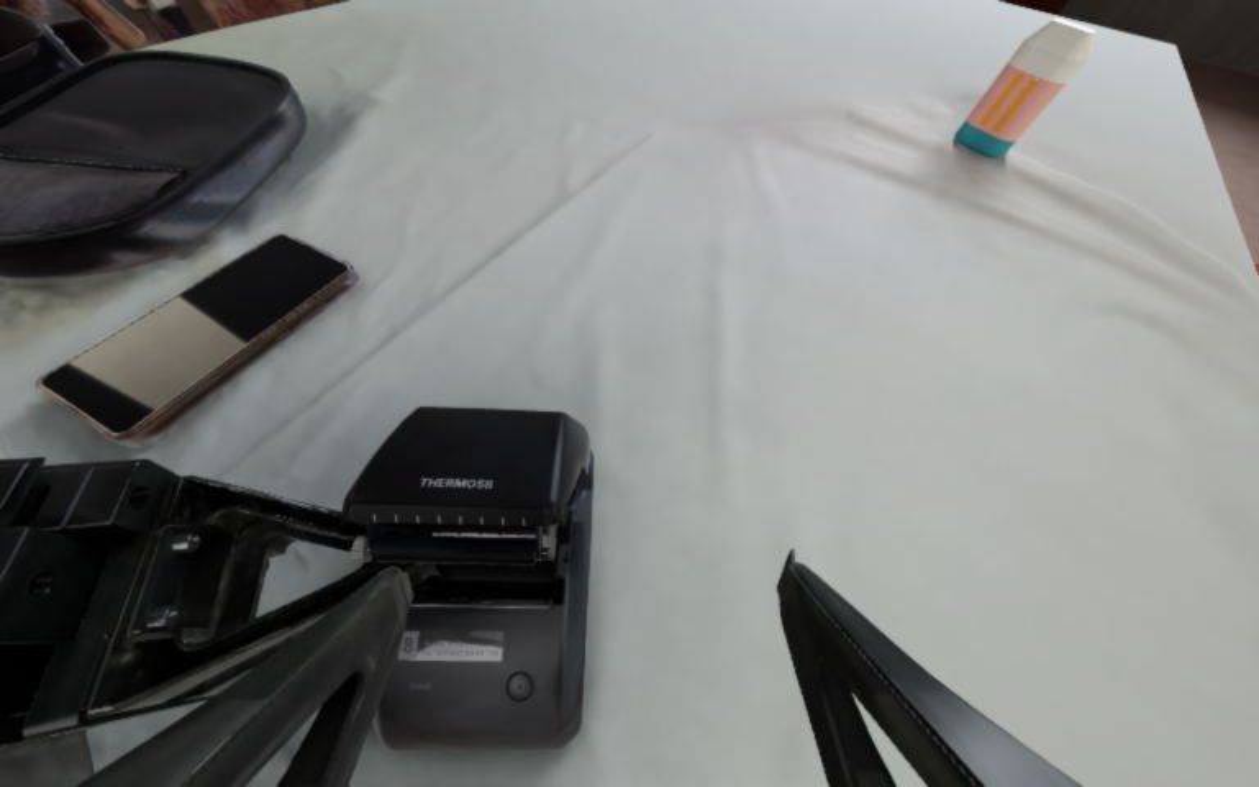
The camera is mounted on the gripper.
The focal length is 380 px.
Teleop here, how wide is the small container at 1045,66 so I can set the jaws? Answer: 6.4 cm
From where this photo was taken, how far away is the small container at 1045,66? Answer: 41.1 cm
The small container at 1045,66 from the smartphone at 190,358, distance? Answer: 81.0 cm
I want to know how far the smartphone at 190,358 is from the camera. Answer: 24.3 cm
